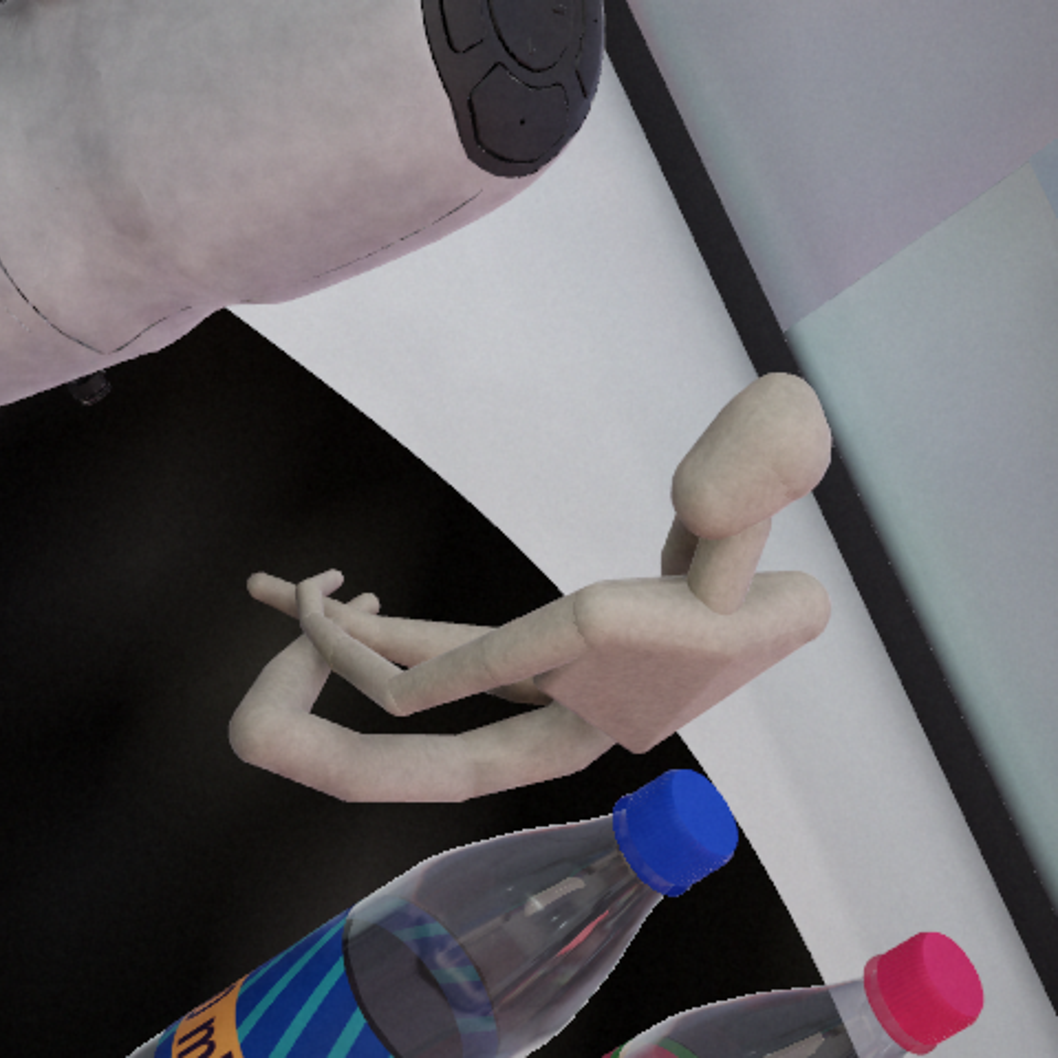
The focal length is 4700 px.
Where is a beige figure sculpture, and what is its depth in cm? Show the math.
Location: (668, 646)
Edge pixels: (231, 747), (766, 539)
Apparent size = √((766 - 231)² + (747 - 539)²) = 574 px
True size ≈ 19.2 cm
Depth = focal length · true size / apparent size = 4700 · 19.2 / 574 = 157.2 cm
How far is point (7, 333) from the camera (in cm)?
107.4
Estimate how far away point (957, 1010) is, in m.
1.35
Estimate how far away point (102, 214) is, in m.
1.05
